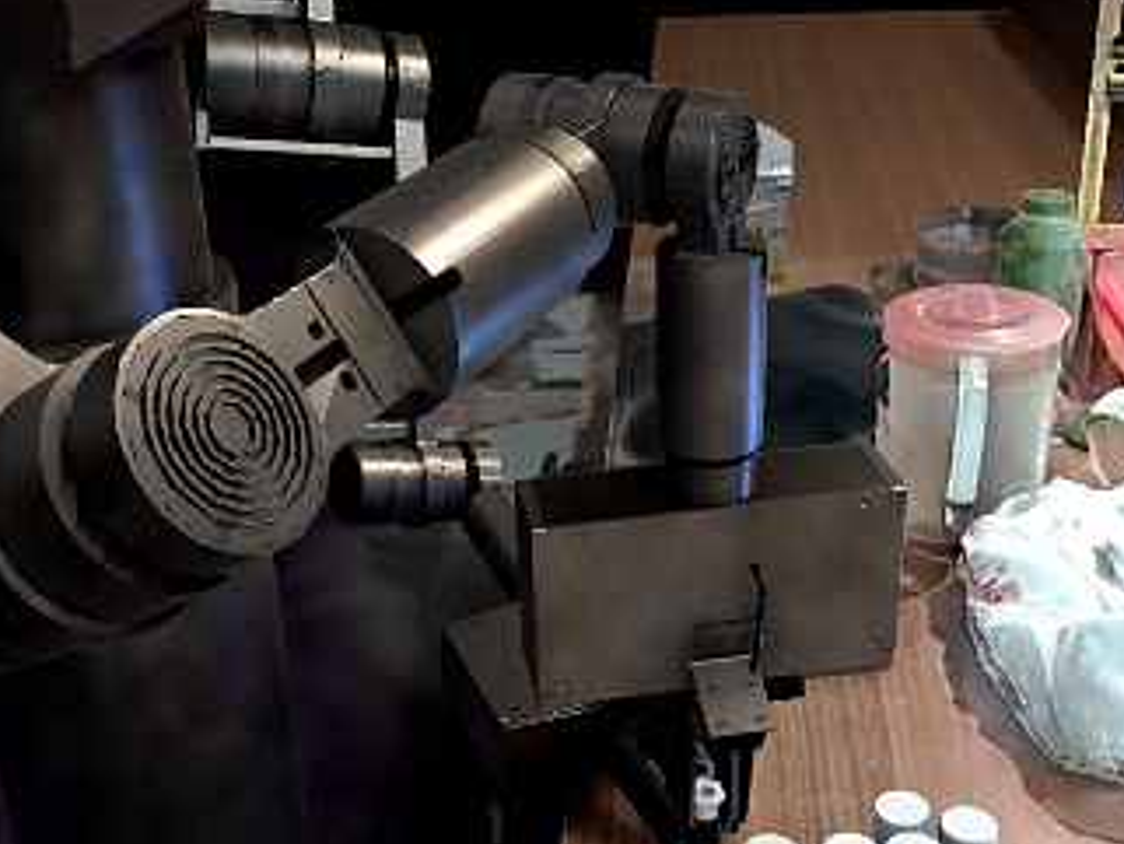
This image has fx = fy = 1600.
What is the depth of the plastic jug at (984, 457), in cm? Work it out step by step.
True span: about 10.0 cm
Endpoints: (889, 453), (1046, 460)
Apparent span = sqrt((1046 - 889)^2 + (460 - 453)^2) = 157 px
Depth = focal length * true span / apparent span = 1600 * 10.0 / 157 = 101.9 cm
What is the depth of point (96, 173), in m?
0.677
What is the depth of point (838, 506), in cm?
63.2
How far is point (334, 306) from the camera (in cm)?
44.2
